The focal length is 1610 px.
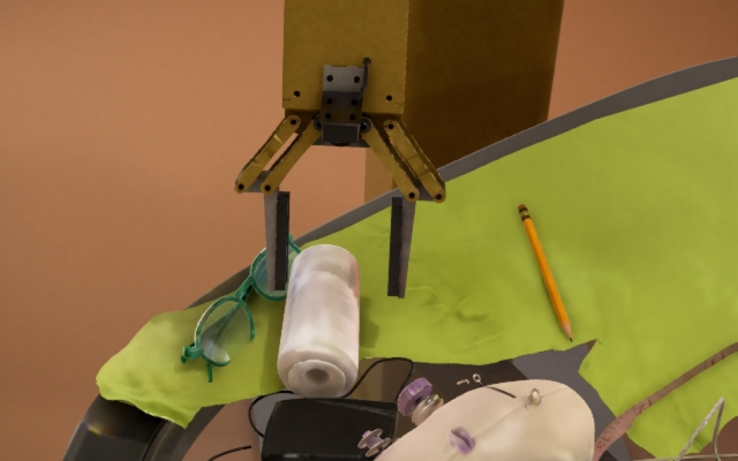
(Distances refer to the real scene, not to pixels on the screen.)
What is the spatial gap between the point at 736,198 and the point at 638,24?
4.569ft

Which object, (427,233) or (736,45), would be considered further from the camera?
(736,45)

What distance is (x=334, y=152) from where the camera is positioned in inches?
94.40

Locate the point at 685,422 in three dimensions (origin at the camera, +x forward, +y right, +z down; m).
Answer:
(1.121, 0.220, 0.134)

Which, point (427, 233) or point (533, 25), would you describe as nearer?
point (427, 233)

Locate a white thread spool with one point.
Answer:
[334, 301]

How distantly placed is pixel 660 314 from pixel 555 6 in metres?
0.429

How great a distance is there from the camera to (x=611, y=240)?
125.2cm

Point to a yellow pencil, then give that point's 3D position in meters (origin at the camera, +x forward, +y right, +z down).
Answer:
(528, 224), at (1.254, 0.124, -0.005)

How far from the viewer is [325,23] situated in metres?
1.067

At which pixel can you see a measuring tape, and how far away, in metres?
(614,432), 1.115 metres

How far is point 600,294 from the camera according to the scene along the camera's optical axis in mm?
1210

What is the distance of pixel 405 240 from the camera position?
1.120 m

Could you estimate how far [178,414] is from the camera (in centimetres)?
109.9

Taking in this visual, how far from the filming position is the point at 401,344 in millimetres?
1164

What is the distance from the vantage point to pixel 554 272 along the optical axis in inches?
48.21

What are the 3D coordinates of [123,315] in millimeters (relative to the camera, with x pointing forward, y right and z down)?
(2156, -328, 113)

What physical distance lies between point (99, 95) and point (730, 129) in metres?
1.340

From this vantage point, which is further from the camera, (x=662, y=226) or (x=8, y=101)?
(x=8, y=101)

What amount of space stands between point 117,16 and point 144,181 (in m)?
0.398

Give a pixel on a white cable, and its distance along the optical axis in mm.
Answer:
[687,445], 1010 mm
